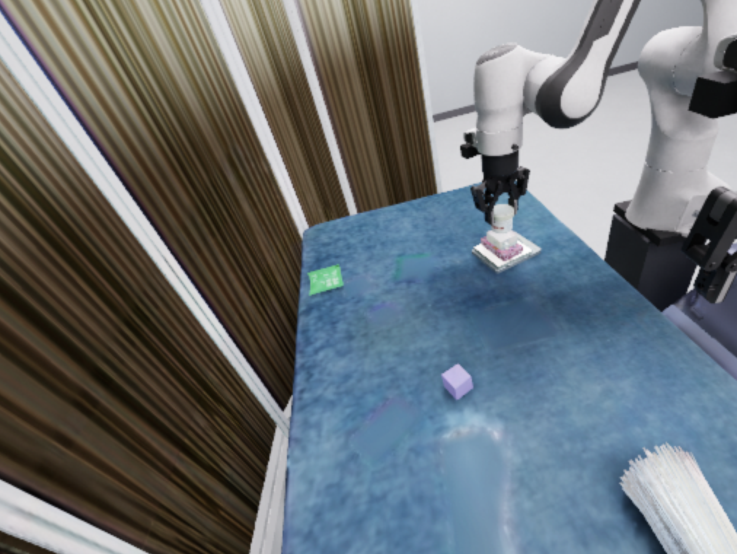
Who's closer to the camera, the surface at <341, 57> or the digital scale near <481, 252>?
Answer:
digital scale near <481, 252>
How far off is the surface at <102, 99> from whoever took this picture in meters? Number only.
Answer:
0.758
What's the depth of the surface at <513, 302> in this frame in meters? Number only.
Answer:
0.755
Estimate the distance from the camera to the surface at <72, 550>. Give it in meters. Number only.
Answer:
0.593
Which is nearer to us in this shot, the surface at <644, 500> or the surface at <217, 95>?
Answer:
surface at <644, 500>
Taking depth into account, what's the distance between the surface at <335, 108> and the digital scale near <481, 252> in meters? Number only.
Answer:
1.013
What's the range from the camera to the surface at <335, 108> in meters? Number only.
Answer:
1.524
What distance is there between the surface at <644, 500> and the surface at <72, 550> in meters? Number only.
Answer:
0.799
